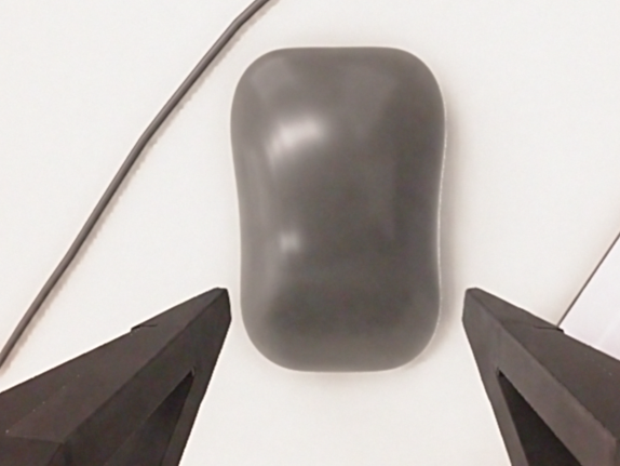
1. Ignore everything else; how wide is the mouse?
To grasp the mouse, the gripper must open about 2.3 inches.
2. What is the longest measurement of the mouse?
In real life, the mouse is about 4.0 inches long.
